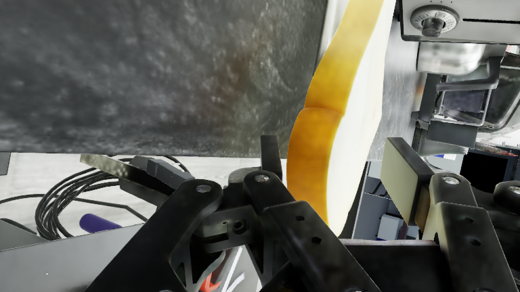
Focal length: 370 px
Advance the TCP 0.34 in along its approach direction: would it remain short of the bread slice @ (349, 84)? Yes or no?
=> Yes.
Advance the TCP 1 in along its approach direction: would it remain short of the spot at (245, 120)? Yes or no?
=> No.
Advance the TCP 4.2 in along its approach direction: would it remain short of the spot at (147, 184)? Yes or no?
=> Yes.
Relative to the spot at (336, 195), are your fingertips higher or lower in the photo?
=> Higher.
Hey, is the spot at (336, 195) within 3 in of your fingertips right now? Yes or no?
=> Yes.
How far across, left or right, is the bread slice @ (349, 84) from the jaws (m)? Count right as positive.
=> 0.012
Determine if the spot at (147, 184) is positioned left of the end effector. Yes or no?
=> Yes.
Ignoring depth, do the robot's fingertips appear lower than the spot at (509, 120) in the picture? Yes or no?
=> Yes.
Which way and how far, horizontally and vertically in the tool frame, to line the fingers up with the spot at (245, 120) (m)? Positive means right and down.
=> [-0.038, -0.012]
